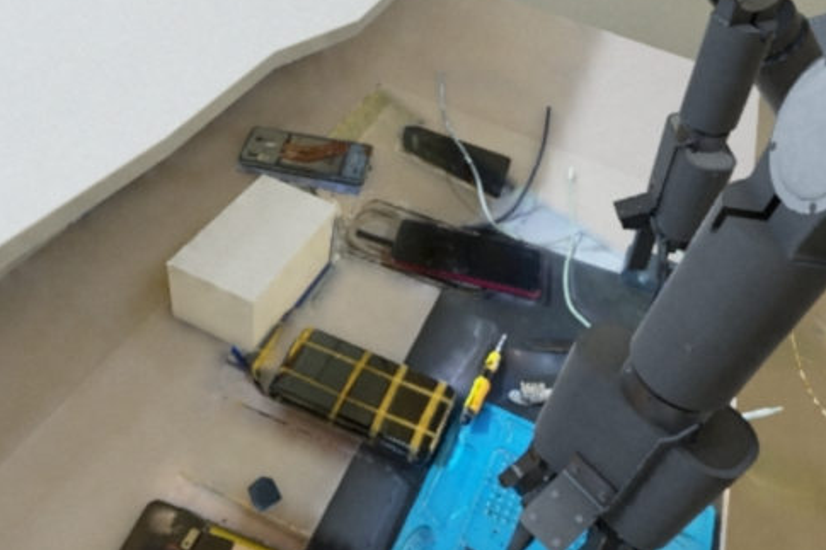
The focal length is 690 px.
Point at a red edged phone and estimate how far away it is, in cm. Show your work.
Pixel: (487, 261)
Edges: (395, 241), (539, 274)
Span in the image = √((539 - 395)² + (274 - 241)²) = 148 px
Physical span ≈ 16.4 cm
Distance from the camera = focal length · physical span / span in the image = 690 · 16.4 / 148 = 76.5 cm
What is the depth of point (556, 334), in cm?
72.8
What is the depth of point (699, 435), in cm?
30.6
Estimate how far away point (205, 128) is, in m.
0.889
